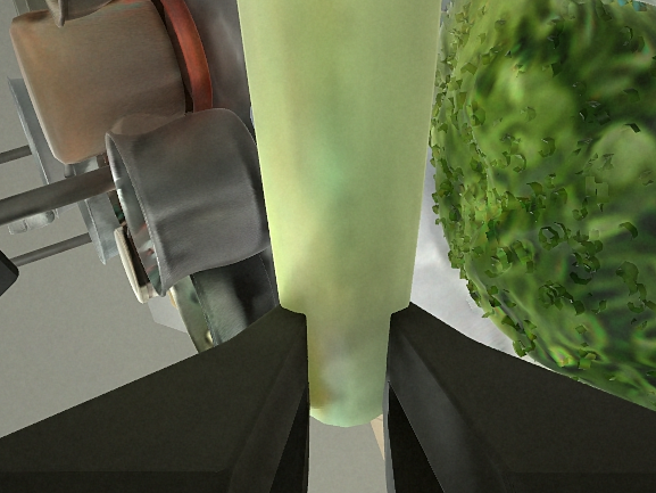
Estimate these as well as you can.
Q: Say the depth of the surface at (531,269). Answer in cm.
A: around 29.9 cm
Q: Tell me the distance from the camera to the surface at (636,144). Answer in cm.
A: around 26.7 cm
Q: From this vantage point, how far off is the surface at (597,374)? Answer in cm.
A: around 30.8 cm
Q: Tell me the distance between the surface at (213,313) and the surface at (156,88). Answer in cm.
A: around 22.3 cm
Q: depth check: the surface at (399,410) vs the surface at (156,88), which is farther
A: the surface at (156,88)
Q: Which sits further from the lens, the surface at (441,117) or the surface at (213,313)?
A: the surface at (213,313)
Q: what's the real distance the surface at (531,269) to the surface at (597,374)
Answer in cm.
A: around 4.5 cm
